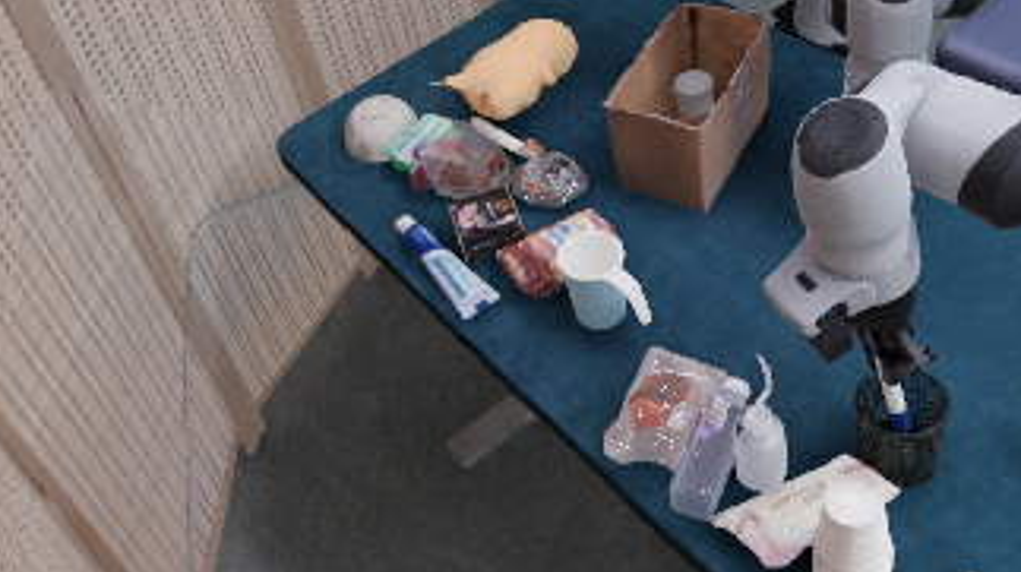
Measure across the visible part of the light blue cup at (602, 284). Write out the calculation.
Real size ≈ 11.7 cm
Edges: (584, 233), (616, 322)
Size in pixels = √((616 - 584)² + (322 - 233)²) = 95 px
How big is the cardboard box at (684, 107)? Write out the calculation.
Real size ≈ 28.2 cm
Edges: (636, 192), (739, 12)
Size in pixels = √((739 - 636)² + (192 - 12)²) = 207 px
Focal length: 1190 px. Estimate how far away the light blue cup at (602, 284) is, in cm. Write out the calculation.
Distance from the camera = focal length · real size / size in pixels = 1190 · 11.7 / 95 = 146.6 cm
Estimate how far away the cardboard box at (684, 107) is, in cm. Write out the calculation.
Distance from the camera = focal length · real size / size in pixels = 1190 · 28.2 / 207 = 162.1 cm
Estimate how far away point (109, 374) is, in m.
1.899
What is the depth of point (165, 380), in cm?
207.8
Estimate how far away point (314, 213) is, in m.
2.468
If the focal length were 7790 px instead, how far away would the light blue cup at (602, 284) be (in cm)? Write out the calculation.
Distance from the camera = focal length · real size / size in pixels = 7790 · 11.7 / 95 = 959.4 cm
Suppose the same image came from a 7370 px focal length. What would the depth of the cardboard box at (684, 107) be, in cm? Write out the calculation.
Distance from the camera = focal length · real size / size in pixels = 7370 · 28.2 / 207 = 1004.0 cm
